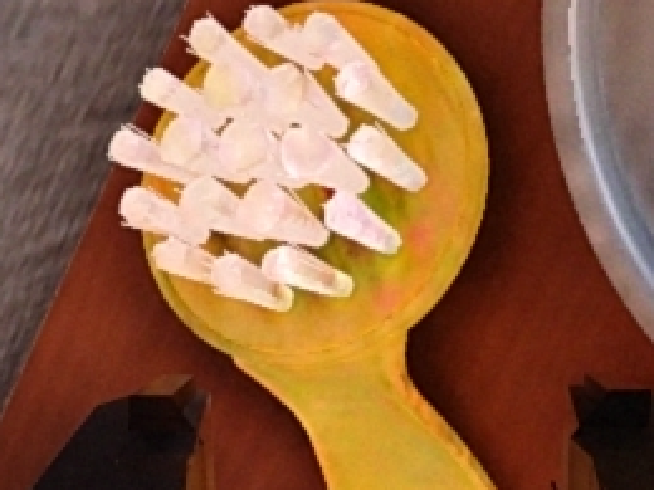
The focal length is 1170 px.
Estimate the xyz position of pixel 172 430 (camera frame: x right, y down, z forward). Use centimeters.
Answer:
(-1.5, 1.8, 11.1)

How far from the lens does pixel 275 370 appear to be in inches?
4.90

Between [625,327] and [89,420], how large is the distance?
0.200ft

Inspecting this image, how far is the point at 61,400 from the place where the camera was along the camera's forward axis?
0.524 feet

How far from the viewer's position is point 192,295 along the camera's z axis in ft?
0.425

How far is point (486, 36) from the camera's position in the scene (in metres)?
0.132

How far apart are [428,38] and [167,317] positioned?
0.172ft

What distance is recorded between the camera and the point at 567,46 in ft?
0.244

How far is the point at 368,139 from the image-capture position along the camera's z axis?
109 mm

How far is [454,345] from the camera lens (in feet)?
0.459

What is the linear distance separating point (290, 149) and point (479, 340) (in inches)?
1.56

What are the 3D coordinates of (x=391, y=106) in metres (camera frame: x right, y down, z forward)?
(0.006, -0.014, 0.117)

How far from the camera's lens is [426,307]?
0.119 m
